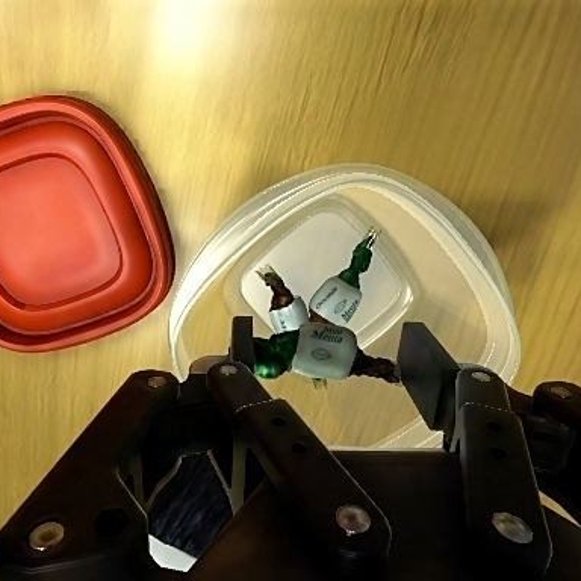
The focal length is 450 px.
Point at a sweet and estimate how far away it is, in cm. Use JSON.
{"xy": [298, 345], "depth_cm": 16.5}
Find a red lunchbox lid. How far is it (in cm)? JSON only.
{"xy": [82, 270], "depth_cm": 22.1}
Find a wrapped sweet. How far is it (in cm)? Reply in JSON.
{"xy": [345, 301], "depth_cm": 21.4}
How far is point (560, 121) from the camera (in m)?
0.203
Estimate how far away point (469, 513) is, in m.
0.077
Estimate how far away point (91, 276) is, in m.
0.223
